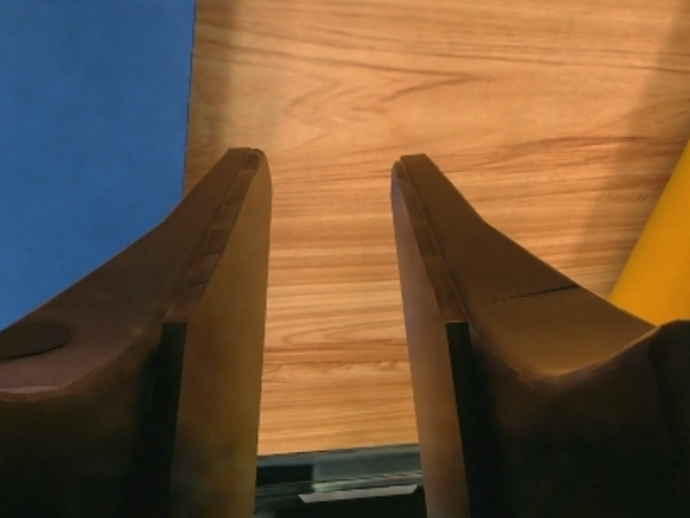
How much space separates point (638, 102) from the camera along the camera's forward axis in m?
0.256

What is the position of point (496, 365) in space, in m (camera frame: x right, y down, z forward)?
(0.012, 0.008, 0.066)

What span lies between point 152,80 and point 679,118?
166mm

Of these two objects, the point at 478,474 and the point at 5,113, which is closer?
the point at 478,474

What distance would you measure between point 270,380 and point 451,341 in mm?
253

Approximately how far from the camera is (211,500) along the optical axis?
0.304ft

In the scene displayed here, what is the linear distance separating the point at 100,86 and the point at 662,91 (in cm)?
16.4

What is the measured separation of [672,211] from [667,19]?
0.067m

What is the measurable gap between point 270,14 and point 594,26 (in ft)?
0.292

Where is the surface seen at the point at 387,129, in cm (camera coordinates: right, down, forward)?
(1.2, -3.7, 24.7)

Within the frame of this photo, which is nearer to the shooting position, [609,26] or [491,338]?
[491,338]

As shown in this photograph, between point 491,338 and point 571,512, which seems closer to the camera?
point 571,512

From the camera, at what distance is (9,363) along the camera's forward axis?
68mm

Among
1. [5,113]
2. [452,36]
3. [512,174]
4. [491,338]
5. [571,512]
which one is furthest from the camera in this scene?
[512,174]

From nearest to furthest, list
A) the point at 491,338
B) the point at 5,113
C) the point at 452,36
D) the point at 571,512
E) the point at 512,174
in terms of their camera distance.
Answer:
the point at 571,512 < the point at 491,338 < the point at 5,113 < the point at 452,36 < the point at 512,174

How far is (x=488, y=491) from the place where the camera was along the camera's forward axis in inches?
2.85

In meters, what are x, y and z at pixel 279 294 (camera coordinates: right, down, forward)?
(-0.022, 0.012, 0.291)

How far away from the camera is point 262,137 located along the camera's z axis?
0.242m

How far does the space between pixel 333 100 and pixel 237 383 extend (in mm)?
140

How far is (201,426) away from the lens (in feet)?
0.285

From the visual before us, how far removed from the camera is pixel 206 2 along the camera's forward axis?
0.209 metres

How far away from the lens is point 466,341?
7.8 cm

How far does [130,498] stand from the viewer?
0.070 meters
